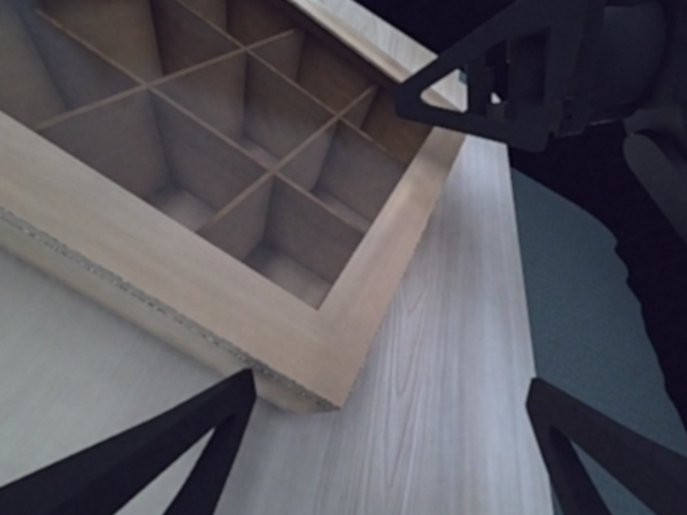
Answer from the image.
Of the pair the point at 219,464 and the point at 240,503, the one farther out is the point at 240,503.
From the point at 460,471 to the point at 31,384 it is 23.0 cm.
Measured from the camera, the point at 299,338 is 9.9 cm away.
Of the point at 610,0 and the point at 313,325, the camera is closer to the point at 313,325.
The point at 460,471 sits 17.6 cm from the camera.
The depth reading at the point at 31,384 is 14.5 cm.
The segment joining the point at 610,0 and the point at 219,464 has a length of 28.4 cm.
